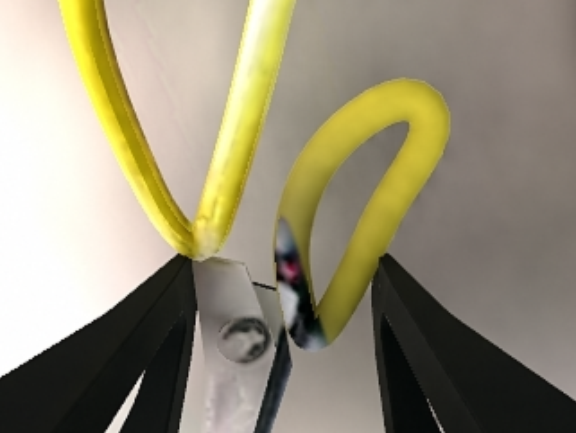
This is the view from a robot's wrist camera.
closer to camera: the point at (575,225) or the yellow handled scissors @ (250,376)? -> The yellow handled scissors @ (250,376).
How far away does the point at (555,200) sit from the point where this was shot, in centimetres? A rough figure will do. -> Around 16 cm.
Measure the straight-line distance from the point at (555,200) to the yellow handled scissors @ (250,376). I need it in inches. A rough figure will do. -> Around 5 in.
